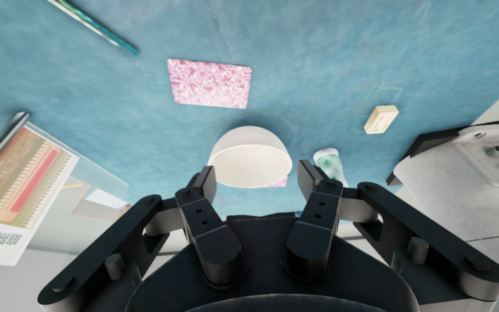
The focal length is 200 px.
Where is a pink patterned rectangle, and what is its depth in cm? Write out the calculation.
Location: (200, 88)
Endpoints: (170, 80), (249, 88)
Apparent size = sqrt((249 - 170)**2 + (88 - 80)**2) = 79 px
Actual size ~ 8.6 cm
Depth = focal length * actual size / apparent size = 200 * 8.6 / 79 = 21.8 cm
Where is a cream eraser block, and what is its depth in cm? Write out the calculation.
Location: (376, 123)
Endpoints: (369, 133), (390, 105)
Apparent size = sqrt((390 - 369)**2 + (133 - 105)**2) = 35 px
Actual size ~ 4.5 cm
Depth = focal length * actual size / apparent size = 200 * 4.5 / 35 = 25.7 cm
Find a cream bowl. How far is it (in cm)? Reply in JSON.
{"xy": [258, 167], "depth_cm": 32.4}
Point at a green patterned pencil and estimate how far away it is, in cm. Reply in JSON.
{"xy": [60, 5], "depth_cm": 14.8}
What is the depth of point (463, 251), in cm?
6.2
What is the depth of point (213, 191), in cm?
14.7
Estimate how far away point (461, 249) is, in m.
0.063
